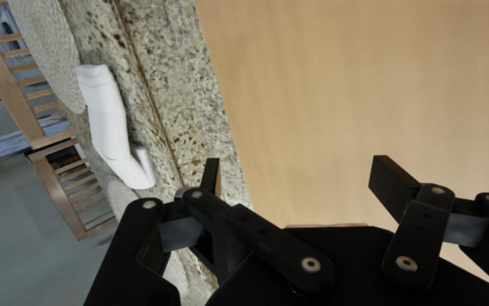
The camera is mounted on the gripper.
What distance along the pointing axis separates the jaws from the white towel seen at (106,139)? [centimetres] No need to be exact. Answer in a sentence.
The white towel seen at (106,139) lies ahead of the gripper tips, along the gripper axis, by 27 centimetres.
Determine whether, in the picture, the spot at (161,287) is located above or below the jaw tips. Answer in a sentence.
The spot at (161,287) appears below the jaw tips in the picture.
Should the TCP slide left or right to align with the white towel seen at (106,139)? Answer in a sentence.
Horizontally, the white towel seen at (106,139) is offset from the gripper to the left.
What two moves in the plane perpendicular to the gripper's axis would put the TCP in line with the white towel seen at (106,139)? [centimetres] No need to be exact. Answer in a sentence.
The in-plane displacement from the gripper axis to the white towel seen at (106,139) amounts to 26 centimetres to the left and 9 centimetres down.
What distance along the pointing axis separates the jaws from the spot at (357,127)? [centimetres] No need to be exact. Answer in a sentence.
Measured along the approach axis, the fingertips are short of the spot at (357,127) by 11 centimetres.
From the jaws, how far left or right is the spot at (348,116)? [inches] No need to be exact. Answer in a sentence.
The TCP must translate sideways to align with the spot at (348,116), by 3 inches to the right.
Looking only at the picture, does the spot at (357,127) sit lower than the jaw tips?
No.
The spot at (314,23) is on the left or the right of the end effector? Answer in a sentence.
The side of the gripper that the spot at (314,23) is on is the right.
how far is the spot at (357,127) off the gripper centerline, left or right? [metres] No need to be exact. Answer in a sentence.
The sideways correction needed to align the end effector with the spot at (357,127) is 0.09 metres to the right.
